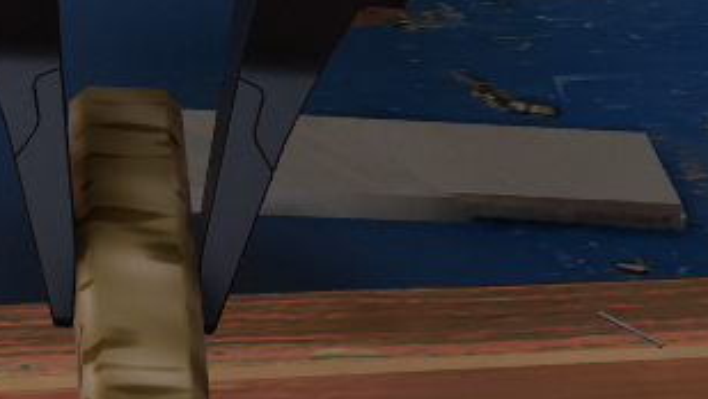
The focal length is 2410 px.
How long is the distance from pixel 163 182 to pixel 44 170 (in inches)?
1.56

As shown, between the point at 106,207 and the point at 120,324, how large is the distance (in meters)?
0.046

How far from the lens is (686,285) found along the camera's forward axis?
67.0cm

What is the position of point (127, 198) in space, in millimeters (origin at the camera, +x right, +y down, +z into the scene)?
(-46, 0, 488)

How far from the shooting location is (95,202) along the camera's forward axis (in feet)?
1.591

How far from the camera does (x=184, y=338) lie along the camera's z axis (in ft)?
1.449

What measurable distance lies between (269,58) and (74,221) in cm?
4.9

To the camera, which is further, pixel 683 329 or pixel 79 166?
pixel 683 329

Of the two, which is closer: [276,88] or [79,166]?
[276,88]

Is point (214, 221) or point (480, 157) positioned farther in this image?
point (480, 157)

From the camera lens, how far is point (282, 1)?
1.484 ft

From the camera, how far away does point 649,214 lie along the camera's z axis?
1.384 meters

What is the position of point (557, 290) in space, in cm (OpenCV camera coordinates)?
(5.5, 2.5, 65.9)

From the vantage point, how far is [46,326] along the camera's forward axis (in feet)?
2.000

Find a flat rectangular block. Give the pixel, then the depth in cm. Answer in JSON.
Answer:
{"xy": [500, 186], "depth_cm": 138.2}

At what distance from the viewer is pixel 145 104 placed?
52.8 cm

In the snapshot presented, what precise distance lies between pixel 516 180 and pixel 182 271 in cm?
93.8

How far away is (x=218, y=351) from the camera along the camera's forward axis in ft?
1.999
